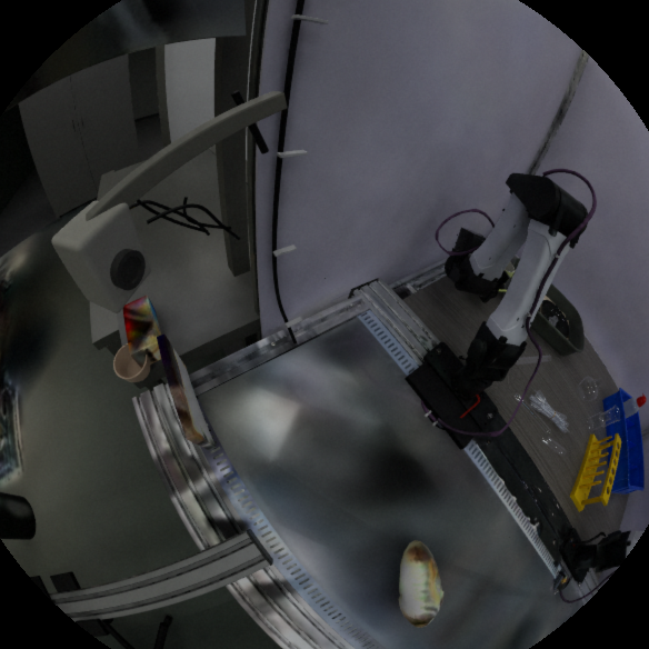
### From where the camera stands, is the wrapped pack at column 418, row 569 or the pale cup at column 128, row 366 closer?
the wrapped pack

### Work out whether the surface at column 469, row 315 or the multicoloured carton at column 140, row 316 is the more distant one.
the surface at column 469, row 315

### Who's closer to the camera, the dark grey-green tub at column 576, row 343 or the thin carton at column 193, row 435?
the thin carton

